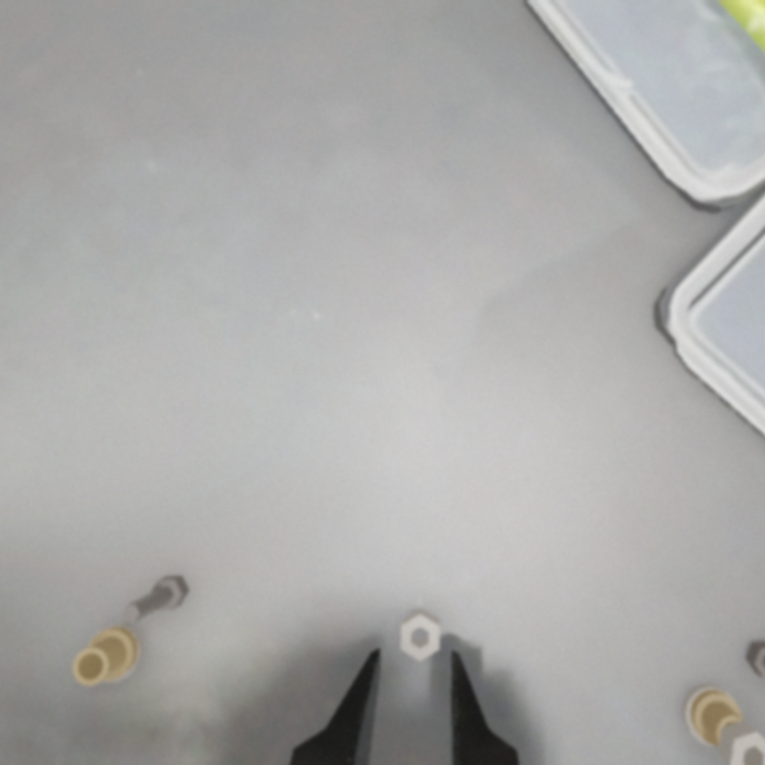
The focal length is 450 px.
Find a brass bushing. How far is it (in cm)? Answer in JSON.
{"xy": [115, 645], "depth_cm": 12.9}
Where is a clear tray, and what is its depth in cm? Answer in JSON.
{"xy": [762, 337], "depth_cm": 14.6}
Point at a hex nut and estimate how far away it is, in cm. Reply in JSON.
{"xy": [421, 620], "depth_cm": 13.1}
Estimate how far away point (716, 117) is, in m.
0.157
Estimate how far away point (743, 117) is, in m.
0.157
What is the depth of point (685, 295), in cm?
14.6
